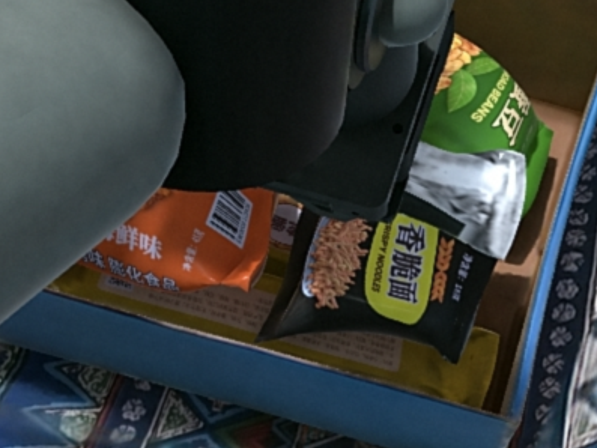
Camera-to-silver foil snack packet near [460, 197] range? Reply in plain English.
The picture puts the silver foil snack packet near [460, 197] at a depth of 47.2 cm.
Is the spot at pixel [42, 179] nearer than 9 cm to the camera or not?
No
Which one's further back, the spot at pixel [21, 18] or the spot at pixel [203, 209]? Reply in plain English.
Seen from the camera, of the spot at pixel [21, 18] and the spot at pixel [203, 209] the further one is the spot at pixel [203, 209].
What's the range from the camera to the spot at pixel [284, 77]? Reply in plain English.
Looking through the camera, the spot at pixel [284, 77] is about 22.5 cm away.
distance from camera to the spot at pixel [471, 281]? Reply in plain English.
The z-distance from the camera to the spot at pixel [471, 281] is 52.8 cm.
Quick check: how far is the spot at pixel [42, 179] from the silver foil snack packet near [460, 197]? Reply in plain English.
The actual distance between the spot at pixel [42, 179] and the silver foil snack packet near [460, 197] is close to 30.2 cm.
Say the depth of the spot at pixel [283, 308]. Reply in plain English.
The spot at pixel [283, 308] appears at a camera distance of 55.2 cm.
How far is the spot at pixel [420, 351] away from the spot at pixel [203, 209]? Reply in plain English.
A straight line from the spot at pixel [420, 351] to the spot at pixel [203, 209] would be 12.6 cm long.
